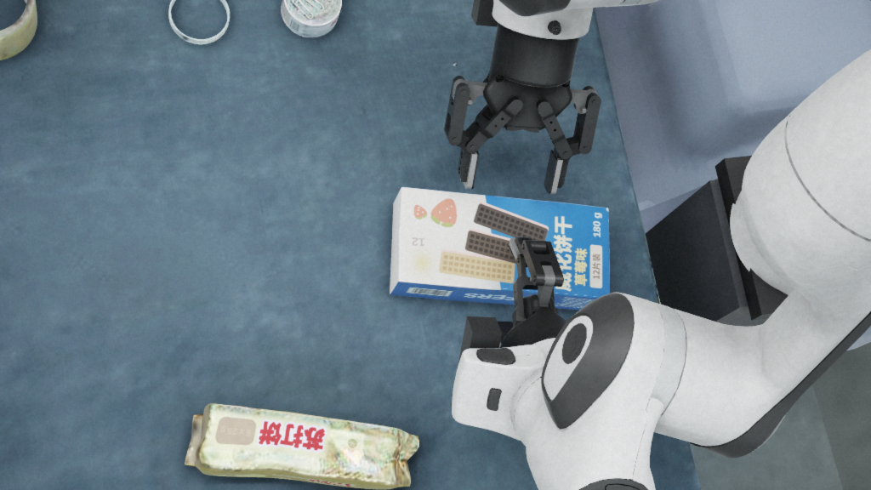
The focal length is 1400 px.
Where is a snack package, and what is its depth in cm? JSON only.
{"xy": [219, 452], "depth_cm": 125.2}
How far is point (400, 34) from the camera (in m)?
1.46
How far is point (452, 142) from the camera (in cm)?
129.3
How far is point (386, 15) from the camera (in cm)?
146.3
